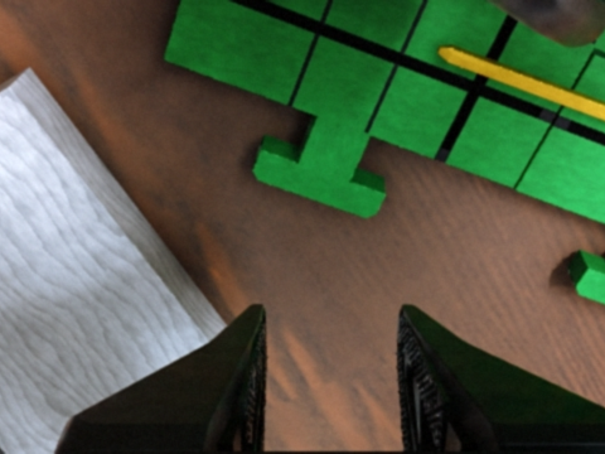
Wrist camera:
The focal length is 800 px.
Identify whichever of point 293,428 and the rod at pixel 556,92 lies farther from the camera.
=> Point 293,428.
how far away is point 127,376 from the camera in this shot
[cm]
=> 33.0 centimetres.
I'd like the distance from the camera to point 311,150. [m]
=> 0.280 metres.
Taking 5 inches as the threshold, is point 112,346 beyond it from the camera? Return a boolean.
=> True
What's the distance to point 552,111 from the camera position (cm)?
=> 26.8 centimetres.
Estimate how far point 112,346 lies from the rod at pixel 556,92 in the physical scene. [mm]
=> 194 millimetres.
